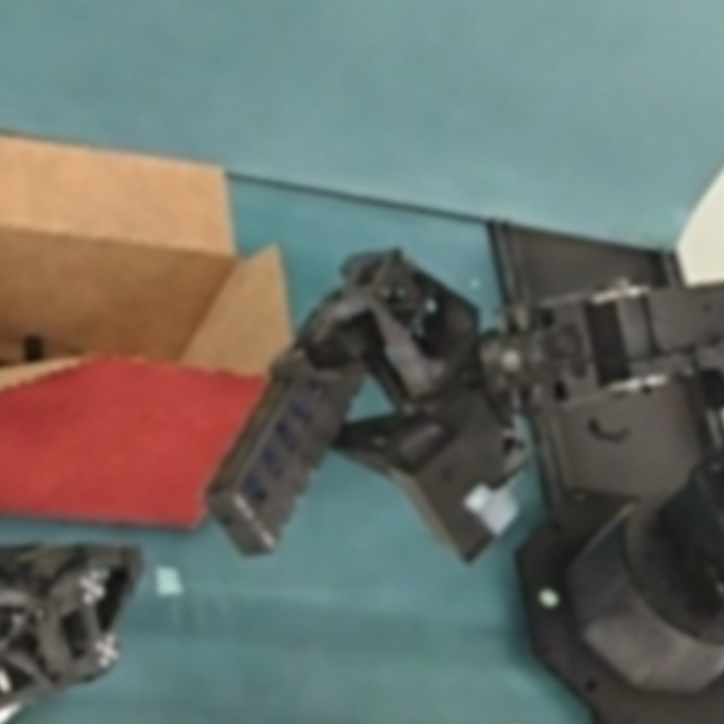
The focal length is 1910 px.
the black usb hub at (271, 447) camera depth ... 1.06 m
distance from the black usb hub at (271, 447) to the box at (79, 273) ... 0.30 m
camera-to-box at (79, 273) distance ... 1.30 m
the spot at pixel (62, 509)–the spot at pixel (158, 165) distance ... 0.24 m
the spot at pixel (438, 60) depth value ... 1.50 m
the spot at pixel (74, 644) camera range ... 0.83 m
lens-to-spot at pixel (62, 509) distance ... 1.28 m
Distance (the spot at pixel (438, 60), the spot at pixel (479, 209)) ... 0.17 m
